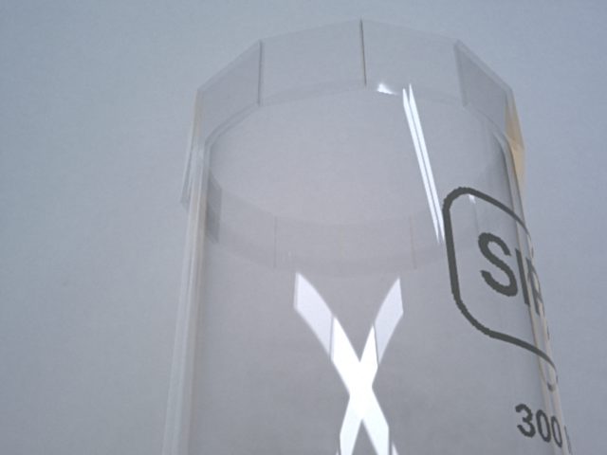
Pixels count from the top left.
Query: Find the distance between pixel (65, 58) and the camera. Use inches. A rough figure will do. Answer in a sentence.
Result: The camera's distance to pixel (65, 58) comes out to 9 inches.
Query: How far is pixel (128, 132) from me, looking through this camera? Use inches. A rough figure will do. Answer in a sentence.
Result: Pixel (128, 132) is at a depth of 8 inches.
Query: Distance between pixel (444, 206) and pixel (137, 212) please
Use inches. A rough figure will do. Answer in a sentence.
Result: Pixel (444, 206) and pixel (137, 212) sit about 4 inches from each other.
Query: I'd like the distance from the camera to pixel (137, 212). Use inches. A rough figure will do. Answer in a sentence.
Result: Pixel (137, 212) is at a depth of 8 inches.
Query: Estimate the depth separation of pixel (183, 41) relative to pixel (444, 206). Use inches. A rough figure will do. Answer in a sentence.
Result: Compared with pixel (444, 206), pixel (183, 41) is farther from the lens by 5 inches.
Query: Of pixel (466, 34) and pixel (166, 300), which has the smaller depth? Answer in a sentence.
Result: Of pixel (466, 34) and pixel (166, 300), the shallower in depth is pixel (166, 300).
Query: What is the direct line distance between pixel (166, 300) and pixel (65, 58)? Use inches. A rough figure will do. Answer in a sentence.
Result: The segment joining pixel (166, 300) and pixel (65, 58) has a length of 4 inches.
